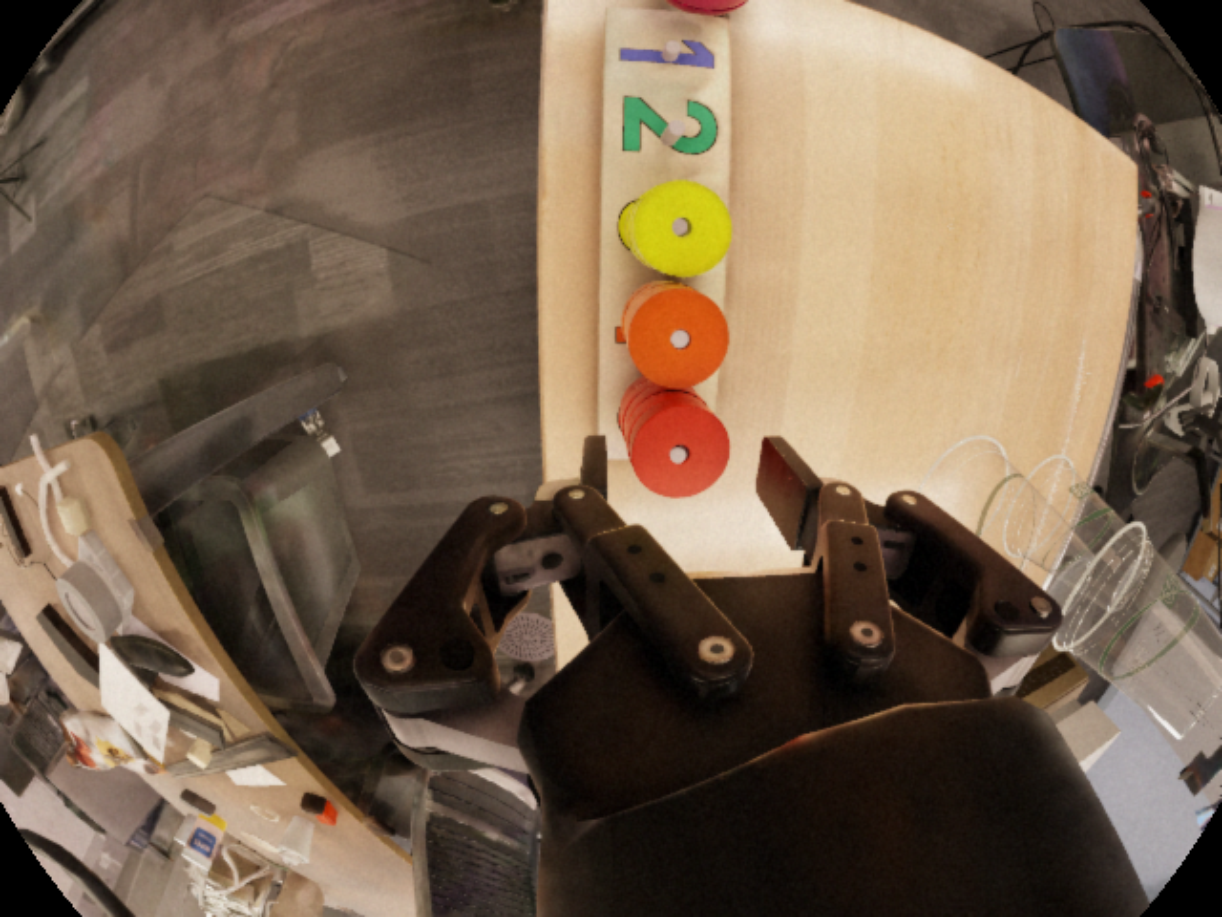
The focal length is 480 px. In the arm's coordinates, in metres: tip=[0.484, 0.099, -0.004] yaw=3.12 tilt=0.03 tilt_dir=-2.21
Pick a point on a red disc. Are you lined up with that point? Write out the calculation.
Red disc: pixel (648, 428)
Where the gripper would land: (668, 425)
Error right in the picture ≈ -0.011 m
Error up in the picture ≈ 0.007 m
Picture right, in the arm's axes = (cos(yaw), sin(yaw)) = (cos(3.12), sin(3.12)) = (-1.000, 0.022)
Picture up, in the arm's axes = (-sin(yaw), cos(yaw)) = (-0.022, -1.000)
Move = error right * picture right + error up * picture up = -0.011 * (-1.000, 0.022) + 0.007 * (-0.022, -1.000) = (0.011, -0.007) m
Target = tip + move = (0.484, 0.099) + (0.011, -0.007) = (0.495, 0.092) m
Length of the move = sqrt(0.011^2 + (-0.007)^2) = 0.013 m
Lined up (within 0.02 m)? 0.013 < 0.02, so yes
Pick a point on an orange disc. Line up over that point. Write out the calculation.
Orange disc: pixel (648, 356)
Where the gripper would land: (668, 425)
Error right in the picture ≈ -0.011 m
Error up in the picture ≈ 0.031 m
Picture right, in the arm's axes = (cos(yaw), sin(yaw)) = (cos(3.12), sin(3.12)) = (-1.000, 0.022)
Picture up, in the arm's axes = (-sin(yaw), cos(yaw)) = (-0.022, -1.000)
Move = error right * picture right + error up * picture up = -0.011 * (-1.000, 0.022) + 0.031 * (-0.022, -1.000) = (0.010, -0.031) m
Target = tip + move = (0.484, 0.099) + (0.010, -0.031) = (0.494, 0.068) m
Length of the move = sqrt(0.010^2 + (-0.031)^2) = 0.033 m
Lined up already (within 0.02 m)? 0.033 >= 0.02, so no
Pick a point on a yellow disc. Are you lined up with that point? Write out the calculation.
Yellow disc: pixel (711, 234)
Where the gripper would land: (668, 425)
Error right in the picture ≈ 0.013 m
Error up in the picture ≈ 0.075 m
Picture right, in the arm's axes = (cos(yaw), sin(yaw)) = (cos(3.12), sin(3.12)) = (-1.000, 0.022)
Picture up, in the arm's axes = (-sin(yaw), cos(yaw)) = (-0.022, -1.000)
Move = error right * picture right + error up * picture up = 0.013 * (-1.000, 0.022) + 0.075 * (-0.022, -1.000) = (-0.015, -0.075) m
Target = tip + move = (0.484, 0.099) + (-0.015, -0.075) = (0.469, 0.024) m
Length of the move = sqrt((-0.015)^2 + (-0.075)^2) = 0.076 m
Lined up (within 0.02 m)? 0.076 >= 0.02, so no
